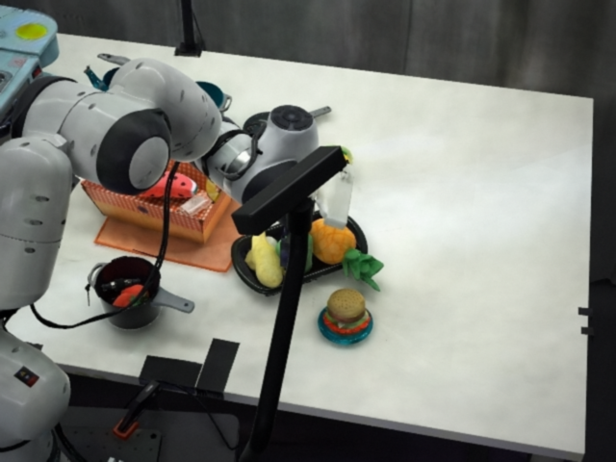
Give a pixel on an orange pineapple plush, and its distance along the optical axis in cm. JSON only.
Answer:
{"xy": [340, 248], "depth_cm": 183.8}

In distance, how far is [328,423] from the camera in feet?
8.46

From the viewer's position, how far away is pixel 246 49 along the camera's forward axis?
2.46 metres

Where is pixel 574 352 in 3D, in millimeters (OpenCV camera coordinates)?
(469, 215, 1762)

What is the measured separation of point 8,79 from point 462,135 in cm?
94.5

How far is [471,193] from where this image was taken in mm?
2031

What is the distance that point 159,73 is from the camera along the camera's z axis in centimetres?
128.2

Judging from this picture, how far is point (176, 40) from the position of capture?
8.334 ft

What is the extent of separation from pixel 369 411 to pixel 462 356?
7.98 inches

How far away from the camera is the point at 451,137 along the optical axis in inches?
84.59

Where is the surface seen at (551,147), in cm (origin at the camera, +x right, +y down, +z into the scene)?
(51.6, -17.7, 212.4)

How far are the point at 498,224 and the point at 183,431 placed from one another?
74.9 cm

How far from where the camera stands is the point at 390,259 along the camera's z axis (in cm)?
191.3

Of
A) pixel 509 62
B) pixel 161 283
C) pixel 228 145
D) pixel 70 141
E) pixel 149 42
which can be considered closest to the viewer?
pixel 70 141

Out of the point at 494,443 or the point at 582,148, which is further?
the point at 582,148

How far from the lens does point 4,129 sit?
6.203ft

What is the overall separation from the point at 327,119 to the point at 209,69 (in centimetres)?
32.4

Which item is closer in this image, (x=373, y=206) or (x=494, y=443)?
(x=494, y=443)
